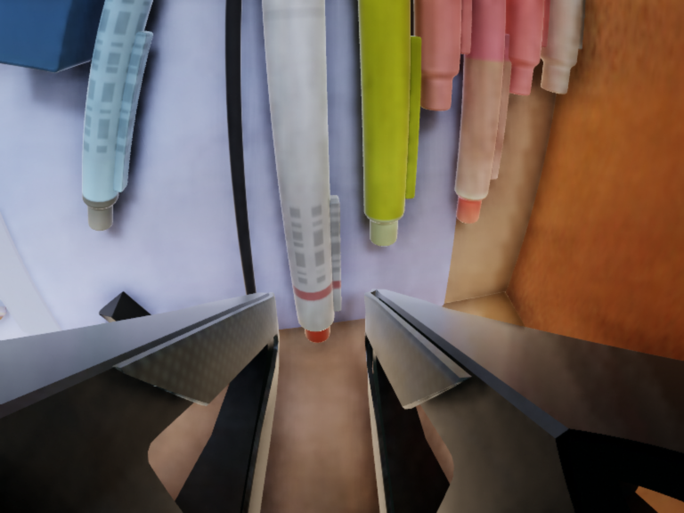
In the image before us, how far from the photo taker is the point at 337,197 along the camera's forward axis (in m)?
0.073

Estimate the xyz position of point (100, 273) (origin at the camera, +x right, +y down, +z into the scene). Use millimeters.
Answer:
(-76, 5, 85)

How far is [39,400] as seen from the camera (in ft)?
0.042

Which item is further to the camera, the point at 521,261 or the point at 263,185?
the point at 521,261

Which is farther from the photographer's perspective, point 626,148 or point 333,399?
point 333,399

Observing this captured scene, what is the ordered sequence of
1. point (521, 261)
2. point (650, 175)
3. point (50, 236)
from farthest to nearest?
point (521, 261) > point (50, 236) > point (650, 175)

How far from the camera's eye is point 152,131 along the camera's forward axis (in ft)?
0.205

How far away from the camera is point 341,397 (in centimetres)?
9.0

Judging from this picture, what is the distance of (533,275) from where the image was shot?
9.6 centimetres

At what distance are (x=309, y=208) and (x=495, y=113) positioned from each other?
0.046 meters

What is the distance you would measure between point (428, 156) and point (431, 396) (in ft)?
0.204

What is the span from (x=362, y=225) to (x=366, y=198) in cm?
1.4

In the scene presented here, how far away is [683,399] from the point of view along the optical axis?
1.0 centimetres

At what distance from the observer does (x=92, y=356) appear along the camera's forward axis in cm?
2.1

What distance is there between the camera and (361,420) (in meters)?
0.084

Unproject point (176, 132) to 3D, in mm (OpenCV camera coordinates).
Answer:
(-36, -27, 64)

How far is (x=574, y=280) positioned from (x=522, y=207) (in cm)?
2.8
